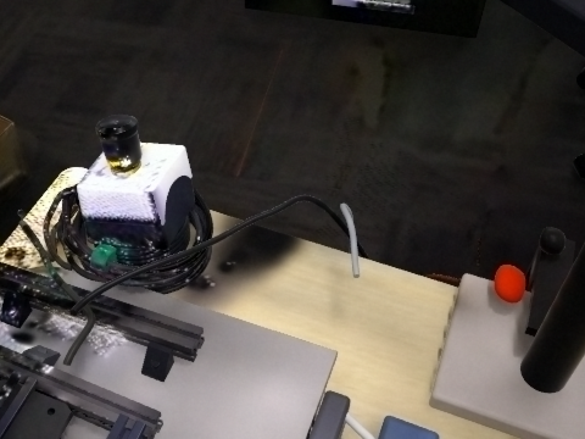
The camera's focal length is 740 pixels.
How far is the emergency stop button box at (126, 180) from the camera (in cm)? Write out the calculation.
Actual size ≈ 9.8 cm
Endpoints: (84, 176), (192, 187)
Size in the image = sqrt((192 - 84)^2 + (187 - 176)^2) = 109 px
Depth = focal length * actual size / size in the image = 740 * 9.8 / 109 = 66.5 cm
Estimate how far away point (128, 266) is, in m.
0.641
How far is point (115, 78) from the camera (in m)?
2.214
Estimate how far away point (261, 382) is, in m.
0.591
